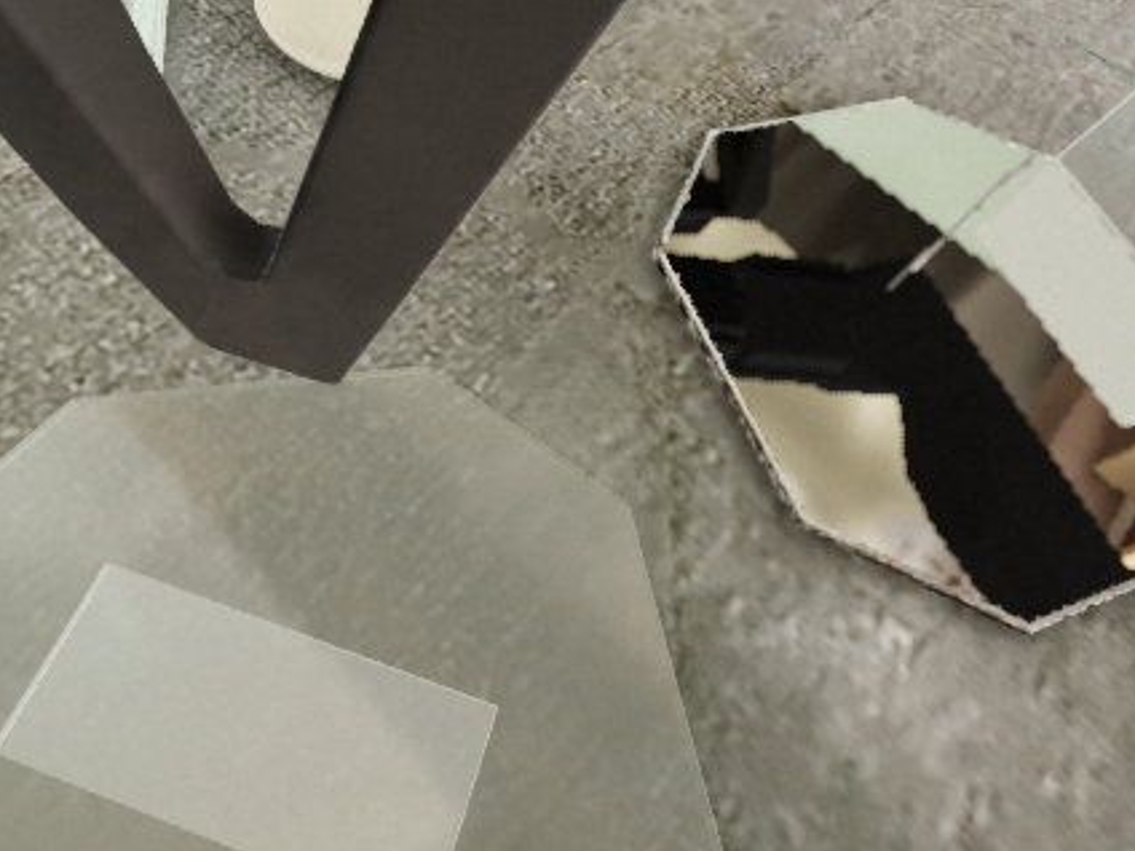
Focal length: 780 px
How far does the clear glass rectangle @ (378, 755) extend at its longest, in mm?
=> 72mm
